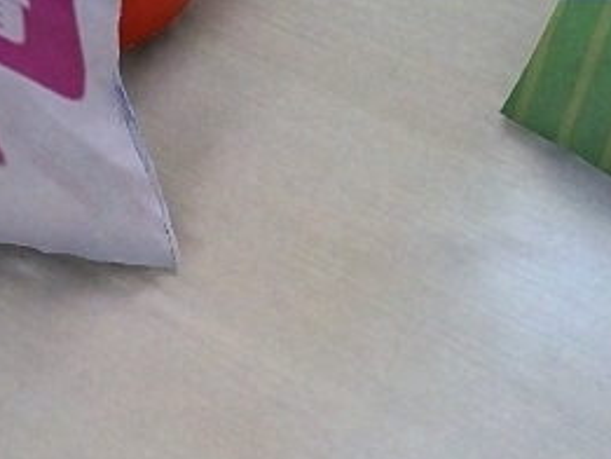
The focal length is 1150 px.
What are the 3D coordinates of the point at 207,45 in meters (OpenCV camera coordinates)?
(-0.033, -0.061, 0.389)

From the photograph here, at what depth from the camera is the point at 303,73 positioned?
38.1 cm

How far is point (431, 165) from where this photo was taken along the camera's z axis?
1.176 feet

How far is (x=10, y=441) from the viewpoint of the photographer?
0.310 meters

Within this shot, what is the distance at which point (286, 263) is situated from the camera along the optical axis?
34.0 cm

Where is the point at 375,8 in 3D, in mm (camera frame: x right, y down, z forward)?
(24, -75, 396)

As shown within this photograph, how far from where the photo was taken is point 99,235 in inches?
12.98

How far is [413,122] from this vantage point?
0.368m

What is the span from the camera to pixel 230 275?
1.109ft

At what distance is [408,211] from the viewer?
0.349 m

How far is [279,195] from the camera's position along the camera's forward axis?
1.160ft

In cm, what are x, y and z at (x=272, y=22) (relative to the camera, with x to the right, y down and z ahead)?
(-1.1, -7.0, 39.4)
